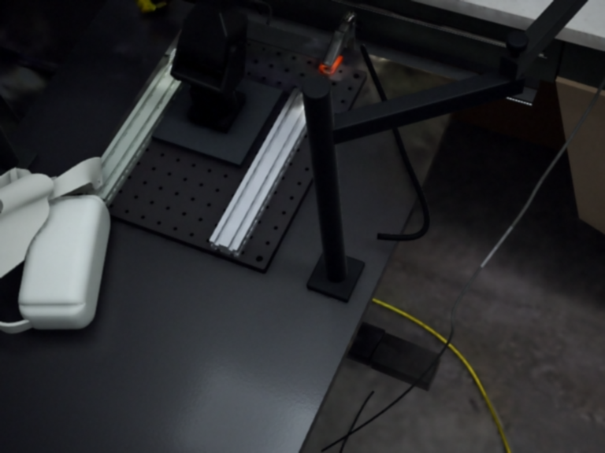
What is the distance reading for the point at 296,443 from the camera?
1110 mm

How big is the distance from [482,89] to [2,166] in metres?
0.716

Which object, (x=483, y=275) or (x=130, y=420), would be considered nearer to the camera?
(x=130, y=420)

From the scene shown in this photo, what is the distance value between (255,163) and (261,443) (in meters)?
0.382

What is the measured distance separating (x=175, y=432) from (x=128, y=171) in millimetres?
381

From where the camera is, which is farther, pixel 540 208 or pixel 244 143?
pixel 540 208

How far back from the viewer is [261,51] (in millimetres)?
1419

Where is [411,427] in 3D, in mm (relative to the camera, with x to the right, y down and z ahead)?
(226, 416, 1971)

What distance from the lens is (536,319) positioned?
207.6 cm

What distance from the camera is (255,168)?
4.225 ft

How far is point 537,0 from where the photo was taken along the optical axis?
4.609ft

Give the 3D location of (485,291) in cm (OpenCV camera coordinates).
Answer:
(40.8, 14.5, 212.2)

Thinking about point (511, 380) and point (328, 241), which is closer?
point (328, 241)

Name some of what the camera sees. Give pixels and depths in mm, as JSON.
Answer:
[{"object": "headset", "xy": [54, 285], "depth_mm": 1160}]

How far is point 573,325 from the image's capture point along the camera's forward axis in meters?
2.062

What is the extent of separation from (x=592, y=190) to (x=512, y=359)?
50.3 centimetres

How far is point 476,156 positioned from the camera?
231.8 centimetres

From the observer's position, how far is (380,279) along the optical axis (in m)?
1.223
